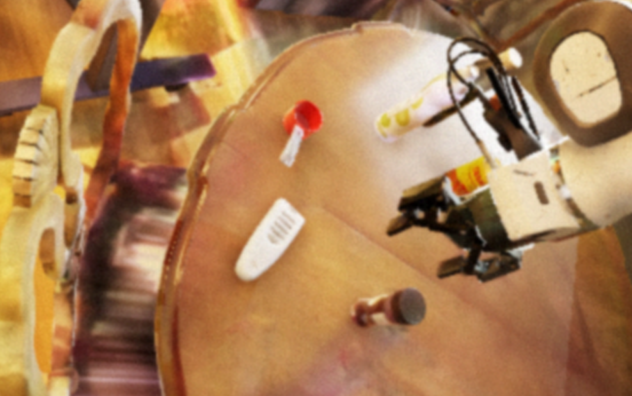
camera proximity the red cup at (309, 123) vs the white remote at (260, 253) ... The white remote
the red cup at (309, 123) to the white spray bottle at (405, 116) dist ... 6.2 inches
nearer to lens (the white spray bottle at (405, 116) / the spot at pixel (217, 276)) ... The spot at pixel (217, 276)
